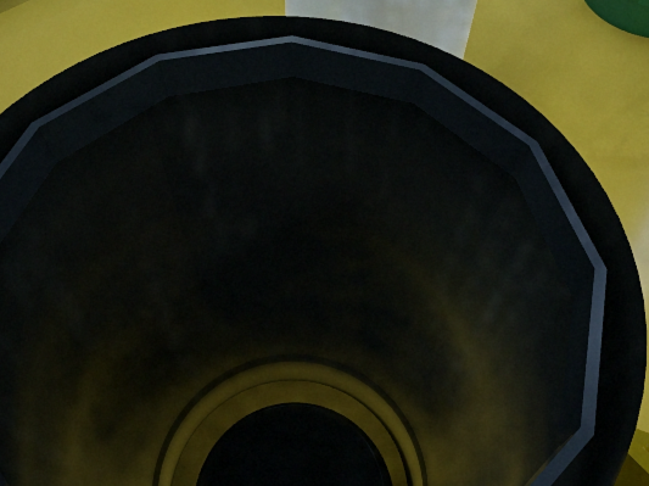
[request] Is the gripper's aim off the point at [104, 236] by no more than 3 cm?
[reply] No
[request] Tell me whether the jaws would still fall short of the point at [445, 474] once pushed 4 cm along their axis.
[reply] No
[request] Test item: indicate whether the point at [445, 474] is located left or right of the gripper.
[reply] Right
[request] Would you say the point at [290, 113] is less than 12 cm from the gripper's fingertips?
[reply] Yes
